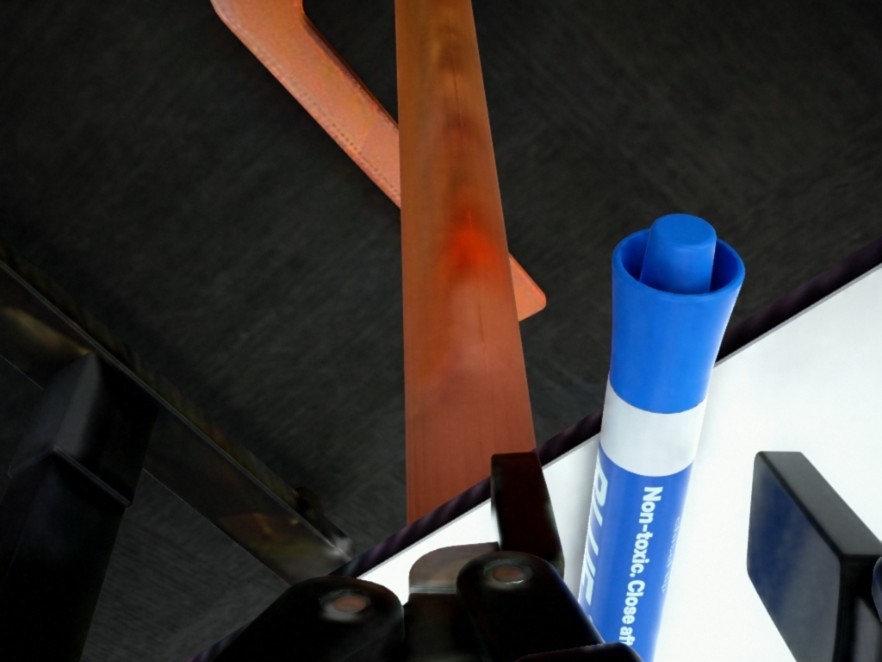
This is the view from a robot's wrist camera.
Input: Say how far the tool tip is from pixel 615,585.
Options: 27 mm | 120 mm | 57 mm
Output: 27 mm
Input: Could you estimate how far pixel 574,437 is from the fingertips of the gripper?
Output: 27 mm
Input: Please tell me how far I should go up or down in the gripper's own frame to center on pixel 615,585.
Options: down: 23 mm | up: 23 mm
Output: down: 23 mm
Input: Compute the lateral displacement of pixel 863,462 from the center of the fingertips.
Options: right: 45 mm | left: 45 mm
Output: right: 45 mm
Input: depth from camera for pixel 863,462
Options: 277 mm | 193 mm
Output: 193 mm
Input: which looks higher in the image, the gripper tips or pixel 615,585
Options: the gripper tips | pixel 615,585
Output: the gripper tips
